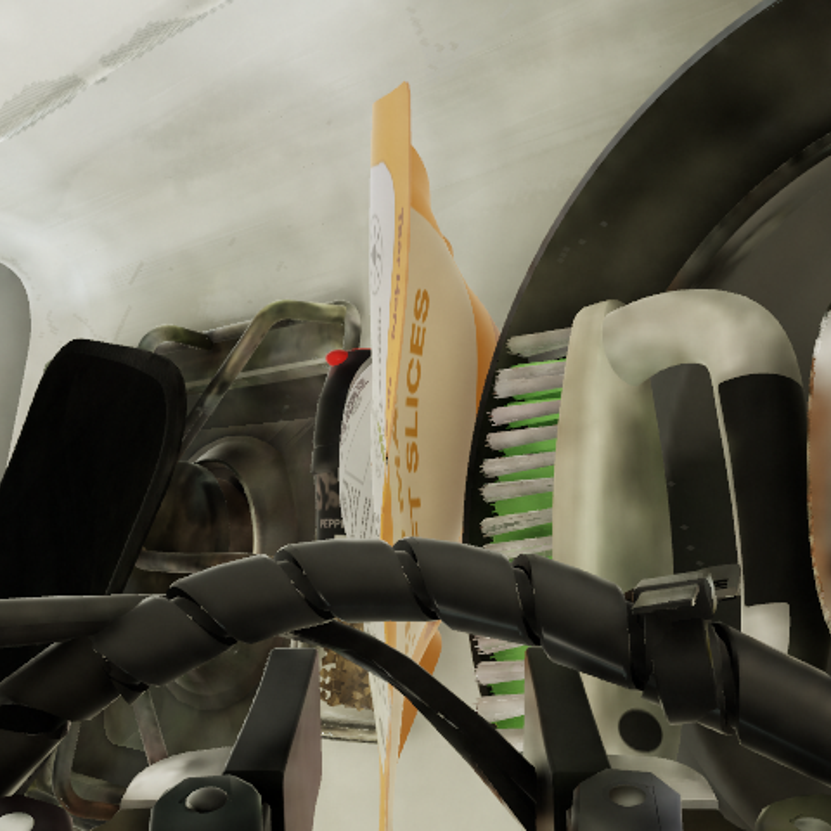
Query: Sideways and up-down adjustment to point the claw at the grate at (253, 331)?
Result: 6.9 cm to the left / 0.9 cm up
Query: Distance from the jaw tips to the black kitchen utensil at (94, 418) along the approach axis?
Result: 32.8 cm
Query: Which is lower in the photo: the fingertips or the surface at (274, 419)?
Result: the fingertips
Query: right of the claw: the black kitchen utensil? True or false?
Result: false
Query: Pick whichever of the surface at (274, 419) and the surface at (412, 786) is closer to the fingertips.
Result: the surface at (412, 786)
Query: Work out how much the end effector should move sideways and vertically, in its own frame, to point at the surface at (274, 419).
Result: 7.3 cm to the left / 4.3 cm down
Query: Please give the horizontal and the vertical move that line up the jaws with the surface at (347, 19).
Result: 2.8 cm to the left / 11.8 cm up
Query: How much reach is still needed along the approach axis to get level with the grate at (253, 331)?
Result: 27.5 cm
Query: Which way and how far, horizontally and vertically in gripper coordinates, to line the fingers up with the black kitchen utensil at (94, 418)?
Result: 14.8 cm to the left / 3.8 cm down
